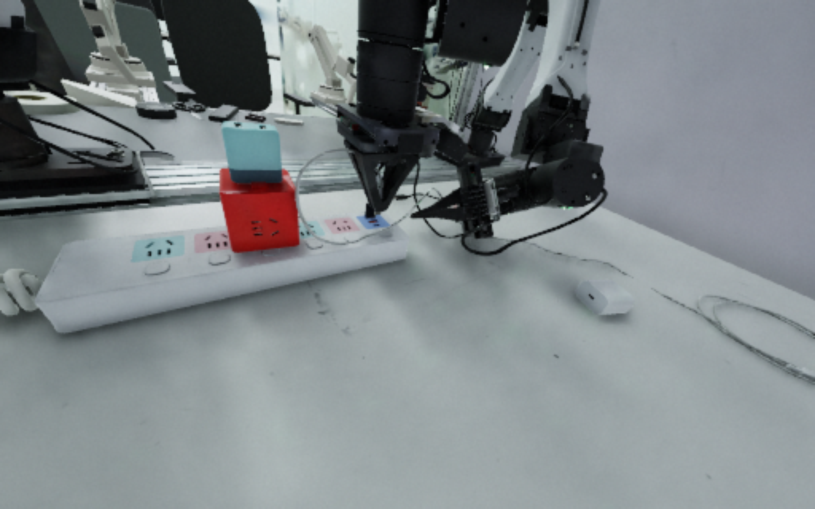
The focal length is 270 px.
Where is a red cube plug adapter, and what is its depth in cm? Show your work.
Location: (276, 217)
Edges: (256, 181), (264, 249)
Apparent span = sqrt((264 - 256)^2 + (249 - 181)^2) = 68 px
Physical span ≈ 6.3 cm
Depth = focal length * physical span / apparent span = 270 * 6.3 / 68 = 25.0 cm
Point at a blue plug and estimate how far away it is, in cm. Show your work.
Location: (263, 148)
Edges: (252, 122), (252, 180)
Apparent span = 180 - 122 = 58 px
Physical span ≈ 4.7 cm
Depth = focal length * physical span / apparent span = 270 * 4.7 / 58 = 21.9 cm
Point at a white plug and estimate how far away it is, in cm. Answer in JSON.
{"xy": [597, 298], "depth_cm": 32.2}
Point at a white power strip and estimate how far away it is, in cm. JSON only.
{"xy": [139, 274], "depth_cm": 21.1}
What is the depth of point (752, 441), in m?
0.225
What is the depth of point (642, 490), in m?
0.180
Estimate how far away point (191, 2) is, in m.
1.329
